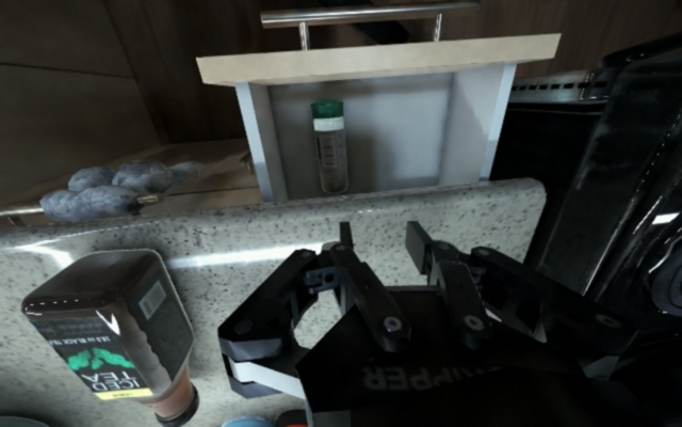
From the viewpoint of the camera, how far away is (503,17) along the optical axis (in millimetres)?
857

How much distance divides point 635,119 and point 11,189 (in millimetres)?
878

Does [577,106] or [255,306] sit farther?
[577,106]

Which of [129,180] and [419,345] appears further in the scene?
[129,180]

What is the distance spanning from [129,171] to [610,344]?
0.412m

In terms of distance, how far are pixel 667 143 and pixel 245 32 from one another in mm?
1043

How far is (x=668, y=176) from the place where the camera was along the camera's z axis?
0.155m

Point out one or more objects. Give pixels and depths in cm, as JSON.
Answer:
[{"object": "small spice jar", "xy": [330, 183], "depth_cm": 31.0}, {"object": "grey dish cloth", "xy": [112, 194], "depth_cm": 25.4}, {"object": "bottle", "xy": [124, 294], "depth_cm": 16.8}]

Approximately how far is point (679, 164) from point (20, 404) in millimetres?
709

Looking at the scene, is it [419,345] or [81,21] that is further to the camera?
[81,21]

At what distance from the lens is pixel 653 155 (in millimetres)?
152

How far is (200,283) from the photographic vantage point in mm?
234

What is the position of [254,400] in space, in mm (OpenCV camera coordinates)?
(-129, 278, 340)

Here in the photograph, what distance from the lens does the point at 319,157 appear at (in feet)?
0.992

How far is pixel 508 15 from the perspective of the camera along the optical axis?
855 millimetres

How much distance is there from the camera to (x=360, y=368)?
6.5 cm

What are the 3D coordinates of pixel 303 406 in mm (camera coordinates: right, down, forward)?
(-59, 302, 359)

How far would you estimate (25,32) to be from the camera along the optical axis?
1.576 feet
